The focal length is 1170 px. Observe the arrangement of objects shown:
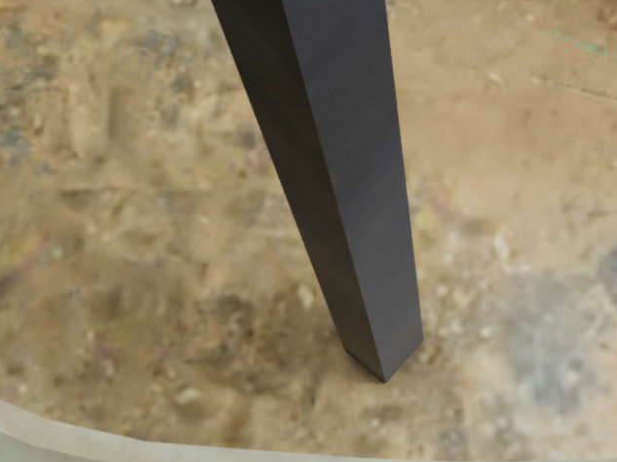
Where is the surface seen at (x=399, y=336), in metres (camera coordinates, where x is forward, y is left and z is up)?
(1.032, -0.080, -0.093)

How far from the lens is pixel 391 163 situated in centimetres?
70.3

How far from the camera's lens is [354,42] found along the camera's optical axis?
546mm

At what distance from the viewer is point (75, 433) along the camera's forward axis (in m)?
0.127

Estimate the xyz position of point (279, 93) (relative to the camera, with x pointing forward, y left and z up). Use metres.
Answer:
(0.575, 0.014, 0.068)

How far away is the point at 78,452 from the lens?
0.409ft

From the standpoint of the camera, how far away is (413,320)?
1.035 metres

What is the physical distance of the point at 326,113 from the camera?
57.4 cm

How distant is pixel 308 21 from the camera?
1.621 feet

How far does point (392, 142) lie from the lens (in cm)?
68.0

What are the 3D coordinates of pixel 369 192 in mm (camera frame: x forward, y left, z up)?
(707, -37, 23)

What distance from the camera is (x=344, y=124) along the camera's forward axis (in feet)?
1.976
